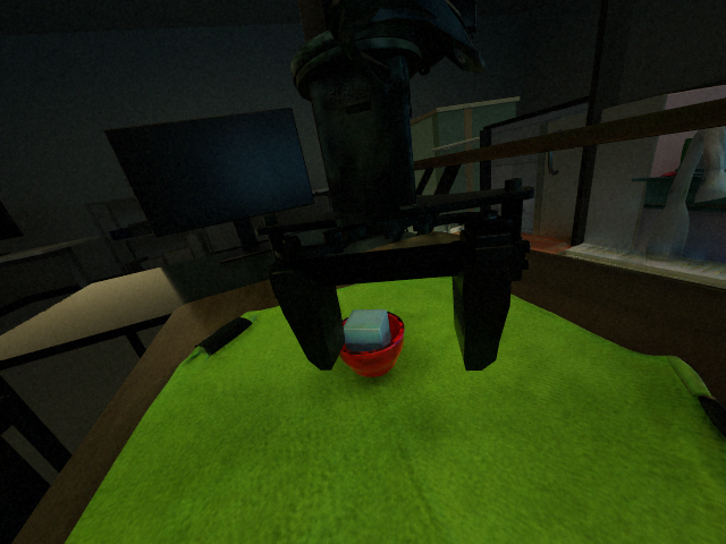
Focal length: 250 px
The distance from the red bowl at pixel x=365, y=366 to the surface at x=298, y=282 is 7.7 cm.
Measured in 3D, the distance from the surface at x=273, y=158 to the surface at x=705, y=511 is 104.4 cm.
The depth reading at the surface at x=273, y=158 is 90.3 cm.
